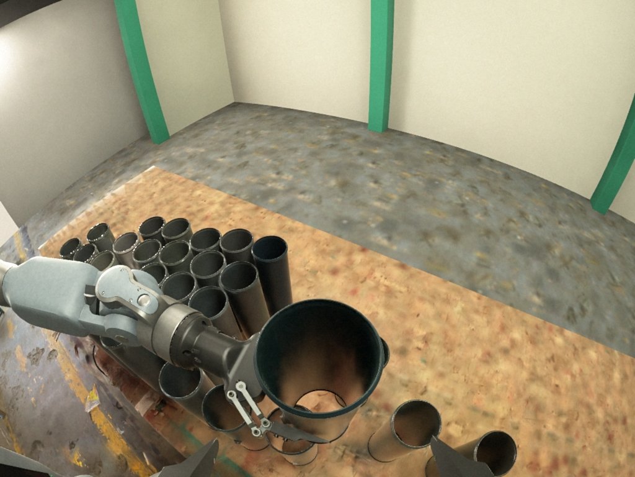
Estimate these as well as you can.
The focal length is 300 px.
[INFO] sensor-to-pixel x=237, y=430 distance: 40 cm
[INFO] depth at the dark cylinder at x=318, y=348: 28 cm
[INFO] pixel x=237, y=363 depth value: 29 cm
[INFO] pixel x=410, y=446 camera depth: 37 cm
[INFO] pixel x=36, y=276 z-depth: 29 cm
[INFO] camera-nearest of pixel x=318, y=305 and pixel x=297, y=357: pixel x=318, y=305
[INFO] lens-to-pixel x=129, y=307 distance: 28 cm
